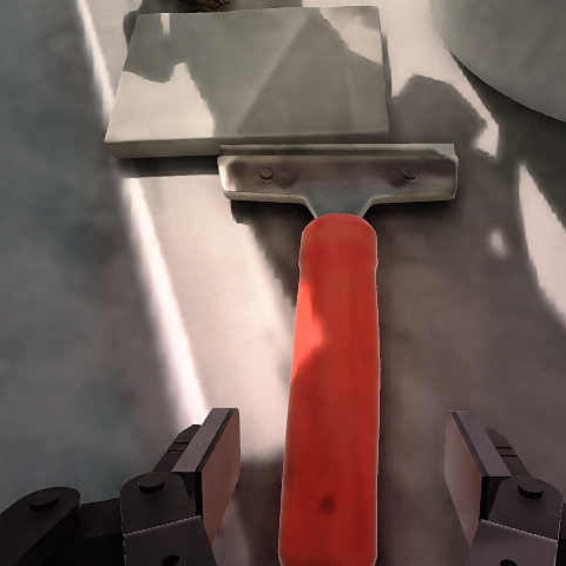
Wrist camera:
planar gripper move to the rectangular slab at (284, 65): 1 in to the left; 5 in up
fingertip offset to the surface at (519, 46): 3 in to the right; 5 in up; 4 in forward
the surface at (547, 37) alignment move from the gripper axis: 3 in to the right; 5 in up
